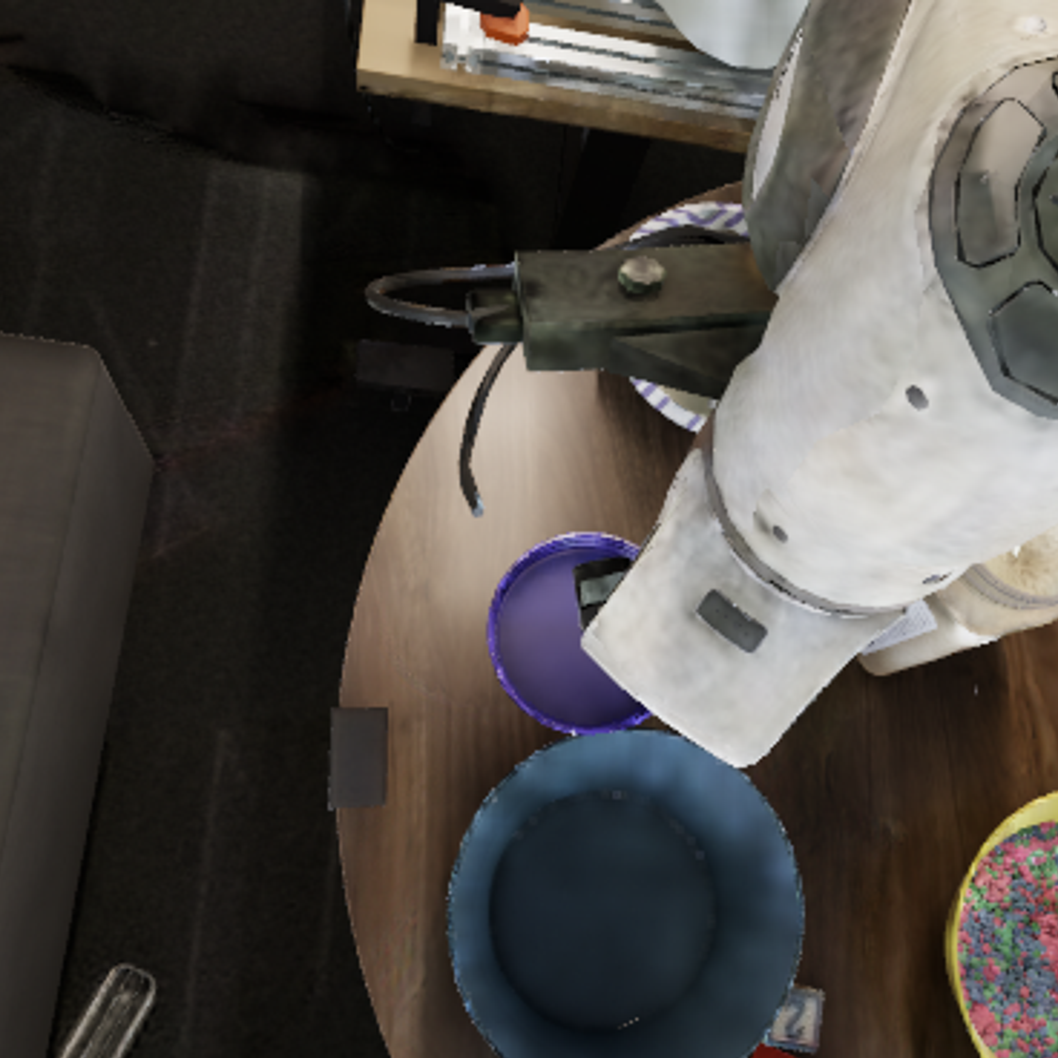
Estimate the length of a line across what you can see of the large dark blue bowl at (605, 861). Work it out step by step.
Actual span ≈ 17.4 cm
Edge pixels: (446, 915), (804, 915)
Apparent span = 804 - 446 = 358 px
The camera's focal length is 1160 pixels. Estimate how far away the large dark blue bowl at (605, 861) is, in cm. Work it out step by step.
Depth = focal length * actual span / apparent span = 1160 * 17.4 / 358 = 56.4 cm
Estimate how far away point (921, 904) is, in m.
0.655
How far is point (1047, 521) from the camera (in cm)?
26.0
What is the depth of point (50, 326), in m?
1.677
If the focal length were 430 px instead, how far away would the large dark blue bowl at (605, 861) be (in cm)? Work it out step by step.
Depth = focal length * actual span / apparent span = 430 * 17.4 / 358 = 20.9 cm
